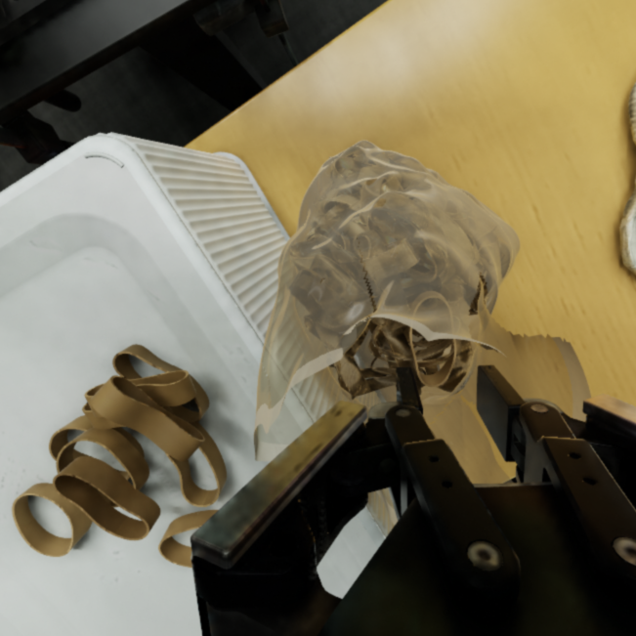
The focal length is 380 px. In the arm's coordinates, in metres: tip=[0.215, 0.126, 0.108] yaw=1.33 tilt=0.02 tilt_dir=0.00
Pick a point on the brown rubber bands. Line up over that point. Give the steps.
Brown rubber bands: at (110, 436)
Where the gripper would land: (425, 343)
Gap right in the image ~ -0.175 m
Gap up in the image ~ -0.039 m
Image right, in the arm's axes = (cos(yaw), sin(yaw)) = (cos(1.33), sin(1.33)) = (0.238, 0.971)
Image up, in the arm's axes = (-sin(yaw), cos(yaw)) = (-0.971, 0.238)
Move = gap right * image right + gap up * image up = -0.175 * (0.238, 0.971) + (-0.039) * (-0.971, 0.238) = (-0.004, -0.179) m
New position = tip + move = (0.215, 0.126) + (-0.004, -0.179) = (0.211, -0.053) m
Length of the move = sqrt((-0.004)**2 + (-0.179)**2) = 0.179 m
Lined up already (within 0.02 m)? 0.179 >= 0.02, so no
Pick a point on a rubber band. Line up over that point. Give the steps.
Rubber band: at (125, 497)
Where the gripper would land: (425, 343)
Gap right in the image ~ -0.162 m
Gap up in the image ~ -0.065 m
Image right, in the arm's axes = (cos(yaw), sin(yaw)) = (cos(1.33), sin(1.33)) = (0.238, 0.971)
Image up, in the arm's axes = (-sin(yaw), cos(yaw)) = (-0.971, 0.238)
Move = gap right * image right + gap up * image up = -0.162 * (0.238, 0.971) + (-0.065) * (-0.971, 0.238) = (0.025, -0.173) m
New position = tip + move = (0.215, 0.126) + (0.025, -0.173) = (0.240, -0.047) m
Length of the move = sqrt(0.025**2 + (-0.173)**2) = 0.175 m
Lined up already (within 0.02 m)? 0.175 >= 0.02, so no
